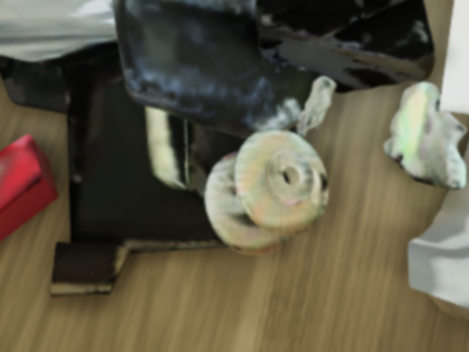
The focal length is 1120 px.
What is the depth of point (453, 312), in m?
0.55
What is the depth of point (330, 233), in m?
0.59
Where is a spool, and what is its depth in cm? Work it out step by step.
Position in the image: (277, 170)
Opposite edges: (212, 227), (318, 157)
Apparent size = sqrt((318 - 212)^2 + (227 - 157)^2) = 127 px
True size ≈ 6.6 cm
Depth = focal length * true size / apparent size = 1120 * 6.6 / 127 = 58.2 cm
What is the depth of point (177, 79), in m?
0.55
